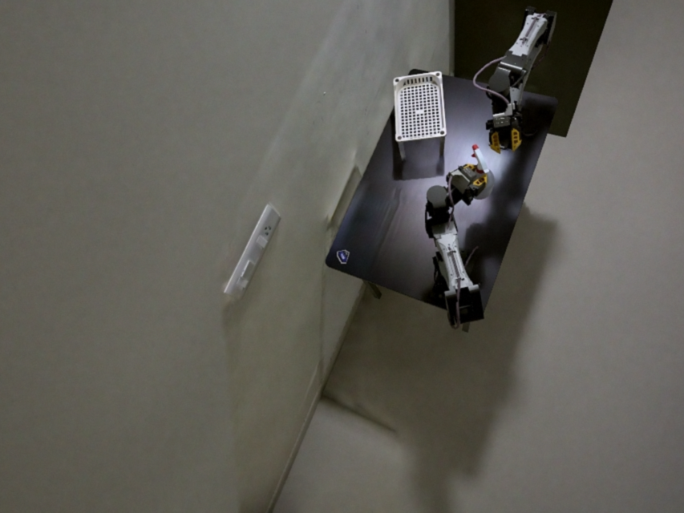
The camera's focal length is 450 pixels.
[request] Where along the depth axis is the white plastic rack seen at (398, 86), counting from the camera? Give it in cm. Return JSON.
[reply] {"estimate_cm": 170}
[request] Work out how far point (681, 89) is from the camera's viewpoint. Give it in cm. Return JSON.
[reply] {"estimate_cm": 231}
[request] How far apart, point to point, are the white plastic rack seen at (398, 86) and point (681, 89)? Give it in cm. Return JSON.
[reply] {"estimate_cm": 170}
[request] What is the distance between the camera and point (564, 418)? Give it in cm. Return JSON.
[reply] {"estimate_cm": 198}
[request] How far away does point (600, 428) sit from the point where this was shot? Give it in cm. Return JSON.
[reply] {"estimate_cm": 193}
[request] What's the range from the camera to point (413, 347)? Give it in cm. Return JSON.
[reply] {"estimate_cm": 222}
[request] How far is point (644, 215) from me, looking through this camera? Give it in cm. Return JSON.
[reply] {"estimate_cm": 216}
